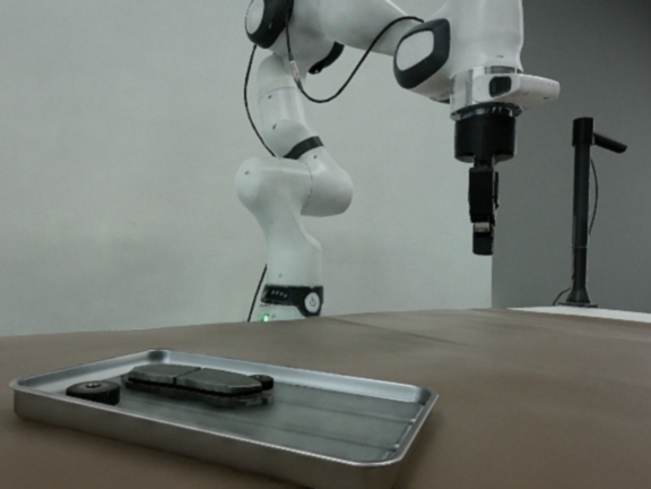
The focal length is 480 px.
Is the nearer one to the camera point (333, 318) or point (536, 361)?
point (536, 361)

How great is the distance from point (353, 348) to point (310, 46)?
66.3 cm

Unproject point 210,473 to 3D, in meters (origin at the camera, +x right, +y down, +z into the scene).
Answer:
(-0.053, 0.105, 0.218)

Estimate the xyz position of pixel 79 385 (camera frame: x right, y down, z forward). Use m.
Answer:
(-0.151, 0.086, 0.287)

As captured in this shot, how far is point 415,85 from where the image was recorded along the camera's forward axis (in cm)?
68.9

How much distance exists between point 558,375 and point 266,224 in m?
0.584

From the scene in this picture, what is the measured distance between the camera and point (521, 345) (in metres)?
0.610

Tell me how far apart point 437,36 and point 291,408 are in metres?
0.532

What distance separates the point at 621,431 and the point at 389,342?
1.060 ft

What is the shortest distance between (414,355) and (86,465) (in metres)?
0.368

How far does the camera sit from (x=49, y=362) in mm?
426

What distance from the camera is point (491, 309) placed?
1.078 meters

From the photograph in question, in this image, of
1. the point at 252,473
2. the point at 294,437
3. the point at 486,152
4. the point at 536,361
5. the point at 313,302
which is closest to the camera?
the point at 252,473

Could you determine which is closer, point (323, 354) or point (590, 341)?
point (323, 354)

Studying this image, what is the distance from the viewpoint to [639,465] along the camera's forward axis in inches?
9.91

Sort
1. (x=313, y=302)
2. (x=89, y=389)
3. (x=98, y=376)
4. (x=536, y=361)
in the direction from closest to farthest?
(x=89, y=389)
(x=98, y=376)
(x=536, y=361)
(x=313, y=302)

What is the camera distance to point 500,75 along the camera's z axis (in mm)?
576

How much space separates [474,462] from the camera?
242 mm

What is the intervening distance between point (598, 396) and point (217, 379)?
0.293m

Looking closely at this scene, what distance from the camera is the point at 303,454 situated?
0.204 m

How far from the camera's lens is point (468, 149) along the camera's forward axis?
2.020 feet

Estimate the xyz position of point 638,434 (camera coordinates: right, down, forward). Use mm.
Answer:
(185, 112, 301)

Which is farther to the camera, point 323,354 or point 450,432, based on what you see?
point 323,354
